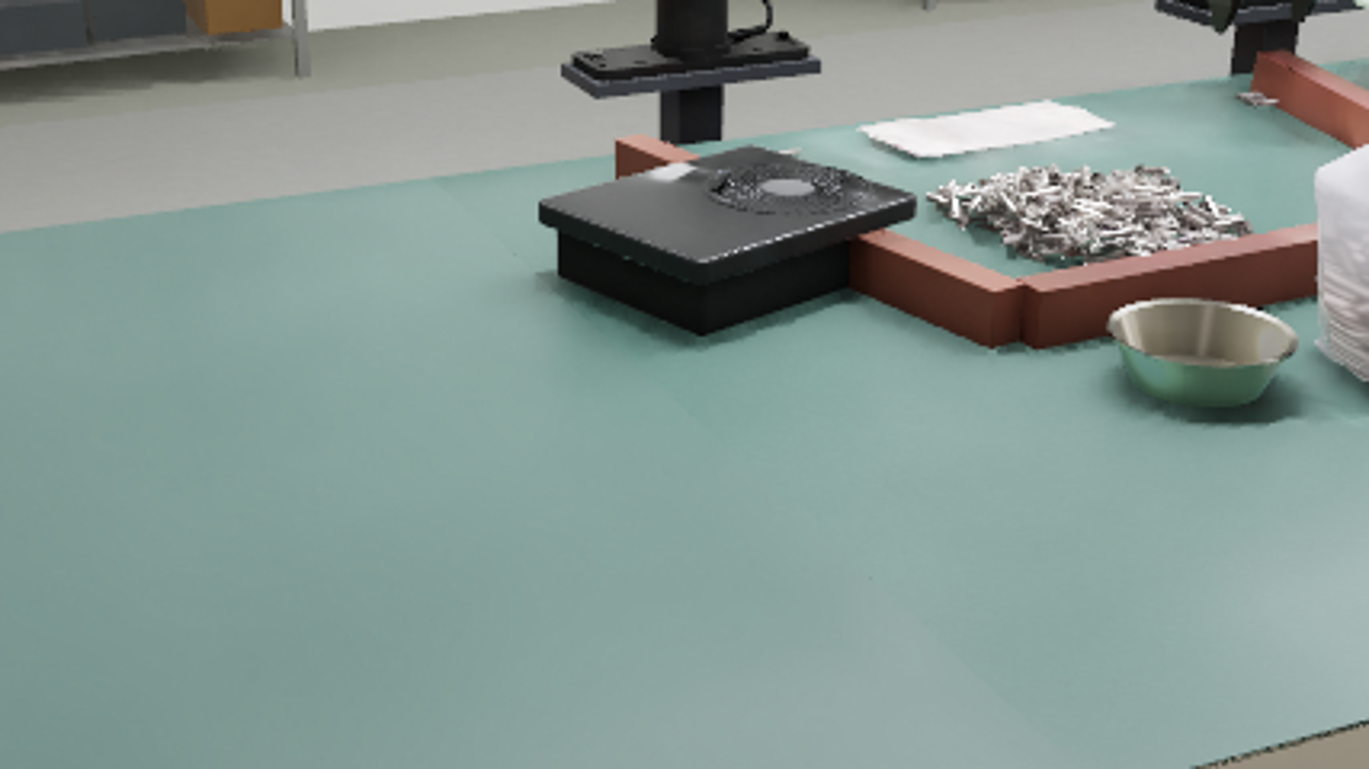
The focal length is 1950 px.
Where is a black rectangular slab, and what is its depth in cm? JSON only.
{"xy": [694, 235], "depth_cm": 116.4}
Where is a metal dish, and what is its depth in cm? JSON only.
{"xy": [1223, 341], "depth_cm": 111.4}
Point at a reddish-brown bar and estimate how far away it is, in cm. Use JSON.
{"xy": [1319, 104], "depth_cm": 153.9}
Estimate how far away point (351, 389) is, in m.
1.091
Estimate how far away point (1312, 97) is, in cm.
154.8
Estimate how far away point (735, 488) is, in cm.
97.4
